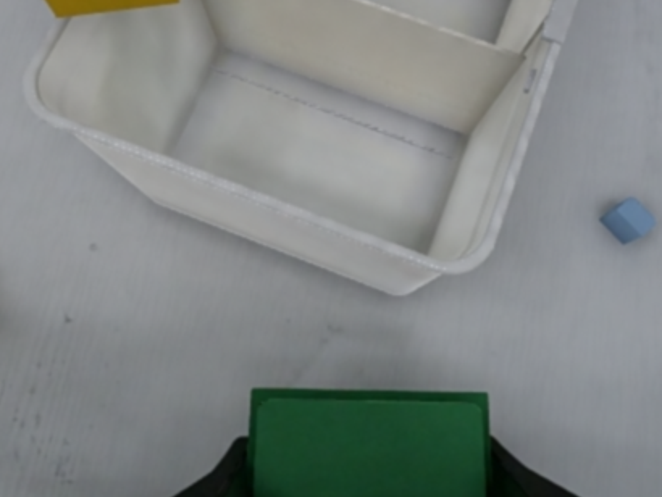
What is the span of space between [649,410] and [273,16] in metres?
0.23

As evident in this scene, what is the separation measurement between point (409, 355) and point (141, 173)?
0.431 ft

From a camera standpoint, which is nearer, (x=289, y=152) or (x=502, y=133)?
(x=502, y=133)

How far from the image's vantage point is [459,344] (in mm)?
238

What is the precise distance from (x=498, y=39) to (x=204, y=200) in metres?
0.17

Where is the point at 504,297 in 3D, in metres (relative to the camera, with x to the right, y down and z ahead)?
(0.078, 0.022, 0.243)

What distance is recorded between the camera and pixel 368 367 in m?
0.23

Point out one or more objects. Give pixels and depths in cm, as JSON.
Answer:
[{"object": "light blue toy brick", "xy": [632, 225], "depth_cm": 23.5}, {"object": "green toy brick", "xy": [398, 446], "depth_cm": 13.9}]

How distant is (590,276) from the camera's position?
245 millimetres

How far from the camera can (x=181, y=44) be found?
0.759ft

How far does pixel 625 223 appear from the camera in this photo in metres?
0.24

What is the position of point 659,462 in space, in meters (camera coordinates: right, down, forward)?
(0.139, 0.091, 0.228)

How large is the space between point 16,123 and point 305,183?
0.452 ft

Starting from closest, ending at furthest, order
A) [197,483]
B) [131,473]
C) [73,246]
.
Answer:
[197,483] → [131,473] → [73,246]

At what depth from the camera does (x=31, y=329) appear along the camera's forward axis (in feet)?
0.78

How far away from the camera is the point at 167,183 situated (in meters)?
0.19

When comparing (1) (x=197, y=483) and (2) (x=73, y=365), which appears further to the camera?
(2) (x=73, y=365)

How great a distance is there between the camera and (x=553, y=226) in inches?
9.86
